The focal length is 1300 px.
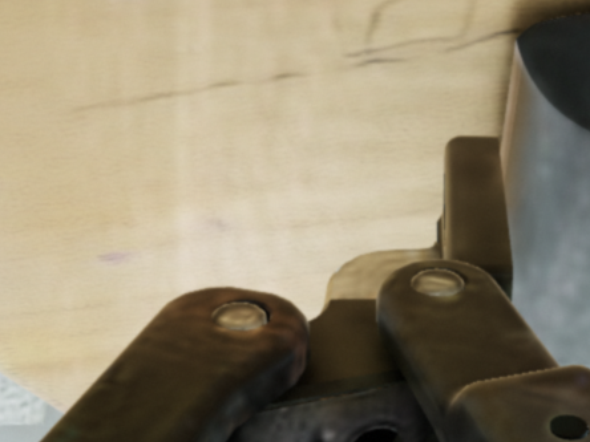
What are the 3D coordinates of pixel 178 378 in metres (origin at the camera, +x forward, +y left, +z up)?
(0.110, 0.010, -0.013)

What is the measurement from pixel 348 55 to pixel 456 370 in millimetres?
80

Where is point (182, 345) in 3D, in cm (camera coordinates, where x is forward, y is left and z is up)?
(11.5, 1.0, -1.1)

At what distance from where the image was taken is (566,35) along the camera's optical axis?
16.4cm

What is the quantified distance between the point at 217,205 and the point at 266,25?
53mm

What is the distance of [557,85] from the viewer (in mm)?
164

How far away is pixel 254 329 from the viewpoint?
4.59 inches

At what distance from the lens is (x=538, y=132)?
0.566 feet

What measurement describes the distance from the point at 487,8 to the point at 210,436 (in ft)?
0.272

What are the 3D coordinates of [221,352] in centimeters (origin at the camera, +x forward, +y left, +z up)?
(11.3, 0.6, -1.1)

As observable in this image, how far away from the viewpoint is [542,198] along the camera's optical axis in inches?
7.29

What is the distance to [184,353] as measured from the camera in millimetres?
113

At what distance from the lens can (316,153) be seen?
0.668 feet

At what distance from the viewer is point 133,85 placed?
190mm

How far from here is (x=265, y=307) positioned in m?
0.120
